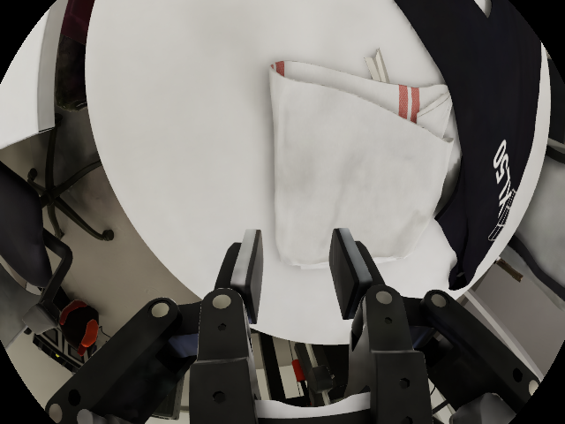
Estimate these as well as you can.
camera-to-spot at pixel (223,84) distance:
11.5 centimetres
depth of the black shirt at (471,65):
11.8 centimetres
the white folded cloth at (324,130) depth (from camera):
13.3 centimetres
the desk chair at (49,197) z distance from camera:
53.3 centimetres
